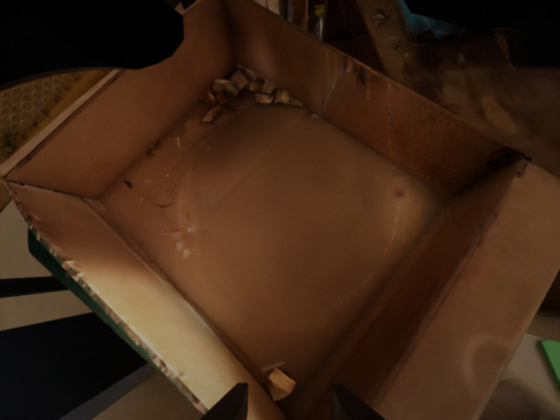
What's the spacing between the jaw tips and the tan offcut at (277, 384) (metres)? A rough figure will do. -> 0.10 metres
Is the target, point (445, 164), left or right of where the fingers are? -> right
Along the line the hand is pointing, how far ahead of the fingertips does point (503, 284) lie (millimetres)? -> 28 millimetres
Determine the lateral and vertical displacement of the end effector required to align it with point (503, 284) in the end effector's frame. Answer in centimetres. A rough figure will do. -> right 11 centimetres, up 4 centimetres
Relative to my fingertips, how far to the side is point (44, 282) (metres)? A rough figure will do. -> left 0.34 metres
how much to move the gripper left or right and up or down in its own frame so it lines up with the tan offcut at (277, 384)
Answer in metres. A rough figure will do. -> left 0.01 metres, down 0.05 metres
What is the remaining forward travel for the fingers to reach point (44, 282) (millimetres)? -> 247 millimetres
